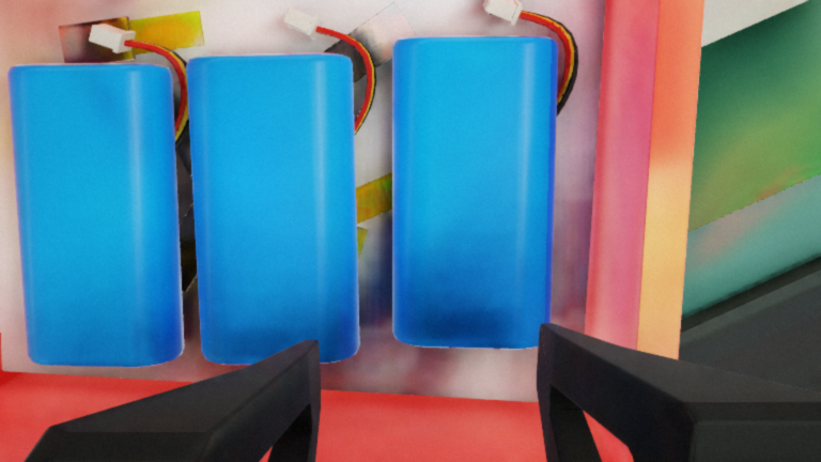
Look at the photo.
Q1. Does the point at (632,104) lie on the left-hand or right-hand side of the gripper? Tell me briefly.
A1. Right, that's it.

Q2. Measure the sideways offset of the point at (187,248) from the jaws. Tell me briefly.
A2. 5.8 cm left, roughly.

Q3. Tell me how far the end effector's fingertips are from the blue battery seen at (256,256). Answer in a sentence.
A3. The fingertips are 4.4 cm from the blue battery seen at (256,256).

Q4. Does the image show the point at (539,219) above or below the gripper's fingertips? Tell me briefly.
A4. In the image, the point at (539,219) is above the gripper's fingertips.

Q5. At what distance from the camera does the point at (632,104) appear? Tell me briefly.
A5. 16.2 cm or so.

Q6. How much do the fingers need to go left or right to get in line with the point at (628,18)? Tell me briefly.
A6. About 4.1 cm right, I think.

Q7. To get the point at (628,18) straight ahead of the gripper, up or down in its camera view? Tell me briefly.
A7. Up, in the camera frame.

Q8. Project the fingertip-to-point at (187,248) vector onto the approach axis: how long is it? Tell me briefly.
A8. 4.0 cm or so.

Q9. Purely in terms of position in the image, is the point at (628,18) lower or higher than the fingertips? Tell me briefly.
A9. The point at (628,18) is higher in the image.

